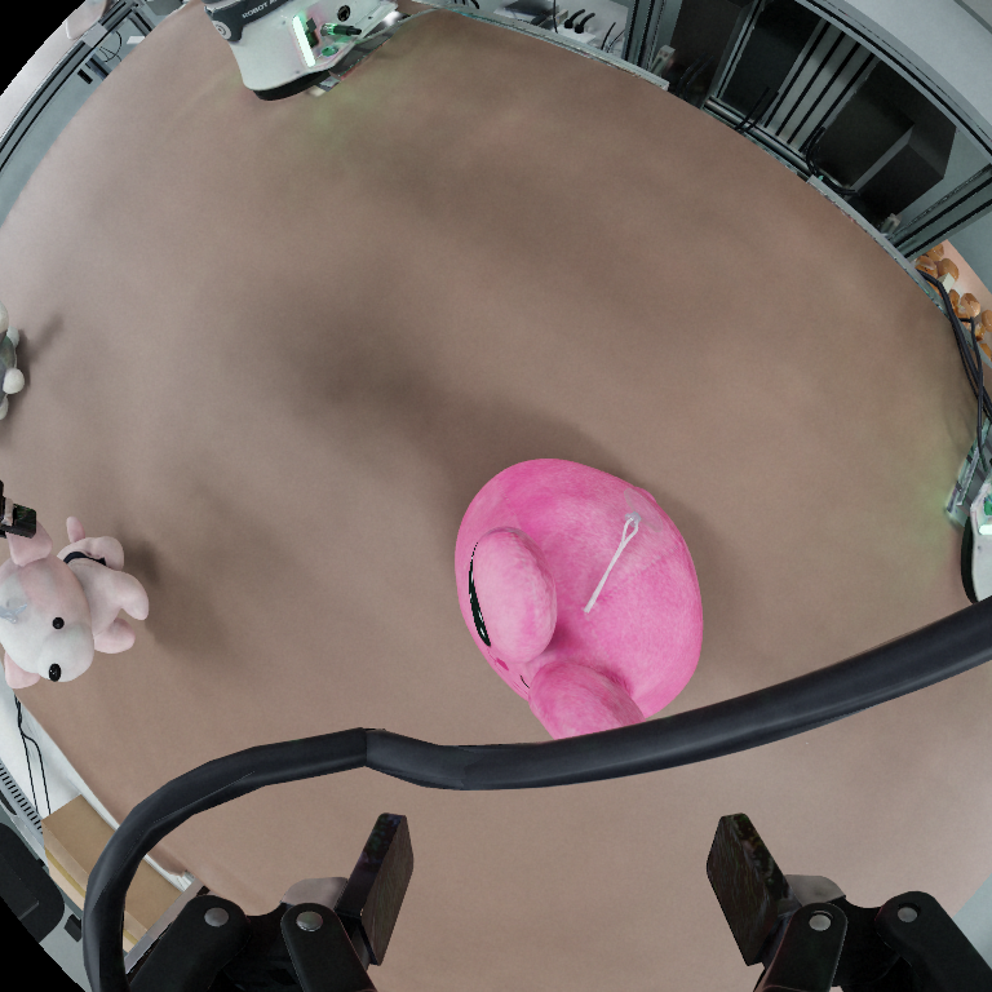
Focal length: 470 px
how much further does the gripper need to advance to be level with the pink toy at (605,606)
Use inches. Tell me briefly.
Approx. 4.6 in.

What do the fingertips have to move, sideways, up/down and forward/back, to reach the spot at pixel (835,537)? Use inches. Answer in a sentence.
That's 10.2 in right, 1.8 in up and 10.6 in forward.

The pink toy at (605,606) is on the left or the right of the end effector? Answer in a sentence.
It's right for the pink toy at (605,606).

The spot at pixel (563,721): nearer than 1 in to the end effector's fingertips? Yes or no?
No.

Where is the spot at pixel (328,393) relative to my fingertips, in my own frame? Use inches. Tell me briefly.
Approximately 7.6 in left, 6.8 in up and 10.5 in forward.

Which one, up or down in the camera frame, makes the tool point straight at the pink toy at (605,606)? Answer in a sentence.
It has to go up to point at the pink toy at (605,606).

